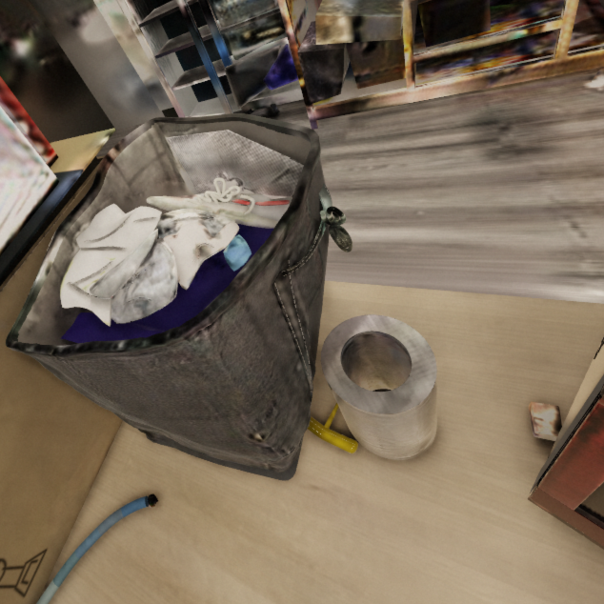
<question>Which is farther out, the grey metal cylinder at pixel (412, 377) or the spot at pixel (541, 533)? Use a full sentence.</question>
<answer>Out of the grey metal cylinder at pixel (412, 377) and the spot at pixel (541, 533), the one further from the camera is the spot at pixel (541, 533).</answer>
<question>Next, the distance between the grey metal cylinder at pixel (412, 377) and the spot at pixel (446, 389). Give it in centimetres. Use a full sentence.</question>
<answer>Measured in 3D, the distance from the grey metal cylinder at pixel (412, 377) to the spot at pixel (446, 389) is 17 centimeters.</answer>
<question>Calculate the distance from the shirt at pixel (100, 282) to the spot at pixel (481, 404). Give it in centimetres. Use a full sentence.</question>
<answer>In the real scene, the shirt at pixel (100, 282) and the spot at pixel (481, 404) are separated by 46 centimeters, point to point.</answer>
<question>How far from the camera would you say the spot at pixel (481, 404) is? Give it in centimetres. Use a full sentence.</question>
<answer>Measured from the camera, the spot at pixel (481, 404) is 54 centimeters away.</answer>
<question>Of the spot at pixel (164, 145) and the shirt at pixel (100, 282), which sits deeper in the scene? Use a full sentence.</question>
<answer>Of the spot at pixel (164, 145) and the shirt at pixel (100, 282), the more distant from the viewpoint is the spot at pixel (164, 145).</answer>
